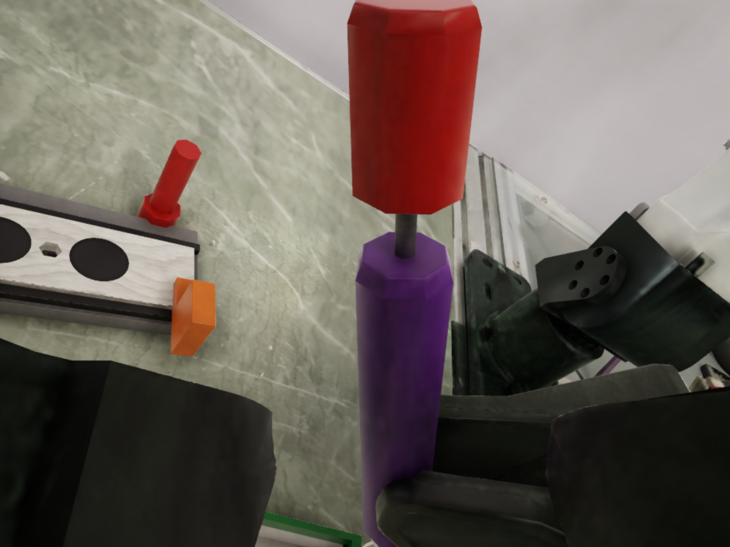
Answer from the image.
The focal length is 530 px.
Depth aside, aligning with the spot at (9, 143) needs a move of eight inches to the left and zero inches up.
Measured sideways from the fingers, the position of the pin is four inches to the left.
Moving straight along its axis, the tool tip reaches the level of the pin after seven inches.
